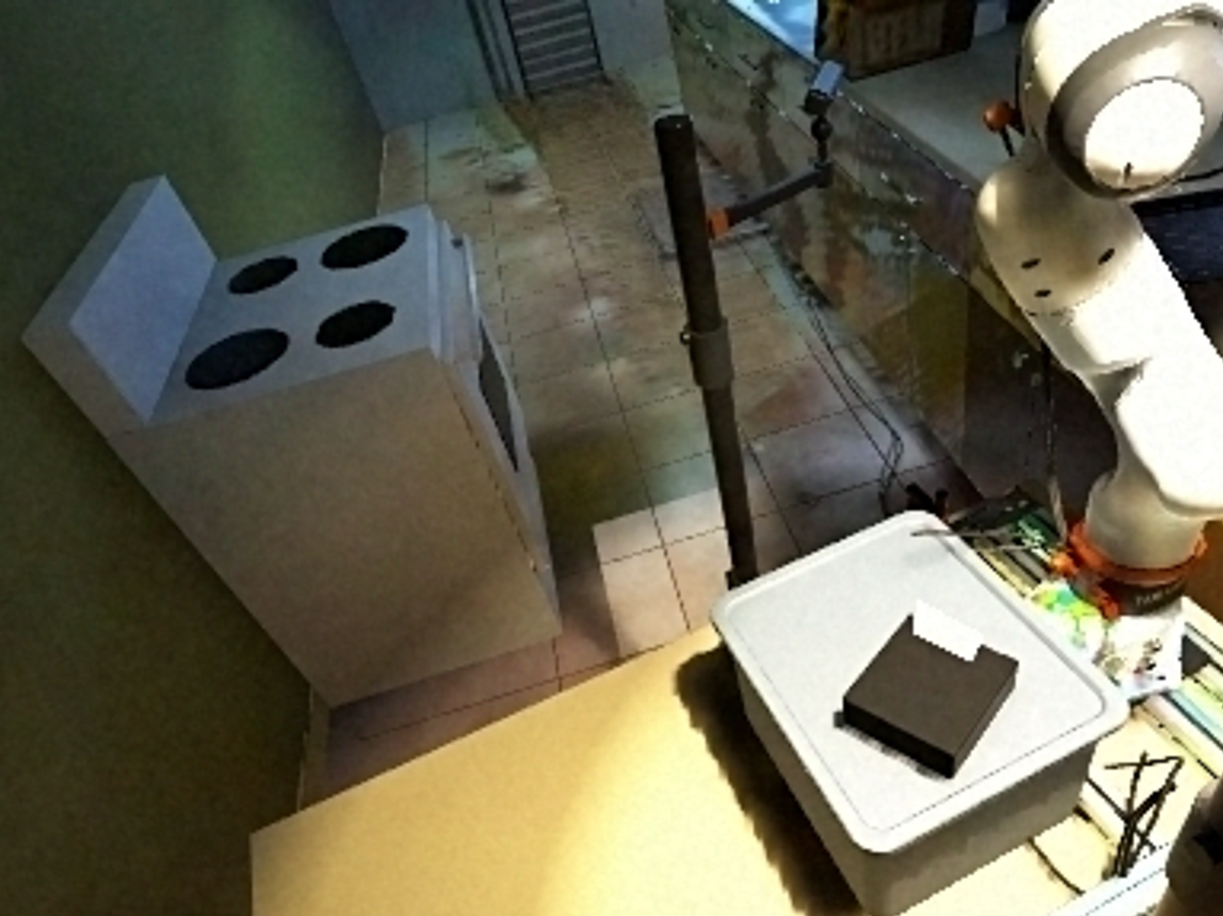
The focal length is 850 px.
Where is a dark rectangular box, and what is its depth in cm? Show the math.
Pixel: (934, 668)
Opposite edges: (891, 748), (970, 629)
Apparent size = √((970 − 891)² + (748 − 629)²) = 143 px
Real size ≈ 14.2 cm
Depth = focal length × real size / apparent size = 850 × 14.2 / 143 = 84.4 cm
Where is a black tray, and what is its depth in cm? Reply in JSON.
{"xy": [1192, 292], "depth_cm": 131.2}
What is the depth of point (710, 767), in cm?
103.8
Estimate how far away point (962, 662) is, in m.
0.807
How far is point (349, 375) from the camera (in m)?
1.659
